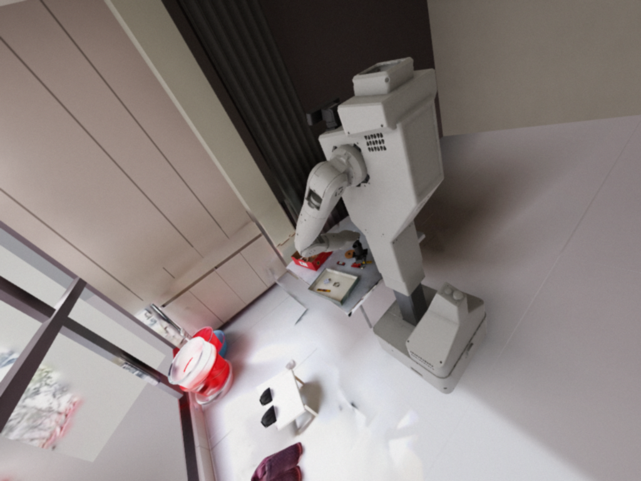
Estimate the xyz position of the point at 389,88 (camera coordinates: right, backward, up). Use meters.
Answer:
(0.185, -0.624, 0.410)

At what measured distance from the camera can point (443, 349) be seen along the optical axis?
1.138m

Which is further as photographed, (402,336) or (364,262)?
(364,262)

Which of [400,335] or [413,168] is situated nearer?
[413,168]

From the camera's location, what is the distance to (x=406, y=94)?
0.635 meters

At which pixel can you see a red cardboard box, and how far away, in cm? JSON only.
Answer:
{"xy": [312, 263], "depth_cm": 173.8}

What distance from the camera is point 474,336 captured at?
1.272 metres

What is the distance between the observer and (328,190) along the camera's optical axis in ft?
2.562

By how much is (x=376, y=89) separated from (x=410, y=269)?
83.0 cm

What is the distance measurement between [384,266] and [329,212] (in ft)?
1.547

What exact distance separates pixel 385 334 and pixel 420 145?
1.185 metres

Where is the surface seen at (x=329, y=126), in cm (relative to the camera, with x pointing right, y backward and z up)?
(3.6, -91.5, 45.0)

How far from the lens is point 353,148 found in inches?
31.96

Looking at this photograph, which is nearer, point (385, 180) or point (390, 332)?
point (385, 180)

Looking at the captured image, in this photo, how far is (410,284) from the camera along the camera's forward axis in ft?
3.934

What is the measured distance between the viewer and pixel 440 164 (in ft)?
2.625

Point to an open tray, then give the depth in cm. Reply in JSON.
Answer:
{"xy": [337, 297], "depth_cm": 148.1}

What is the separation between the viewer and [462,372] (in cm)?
129.5

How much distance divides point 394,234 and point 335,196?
310 mm
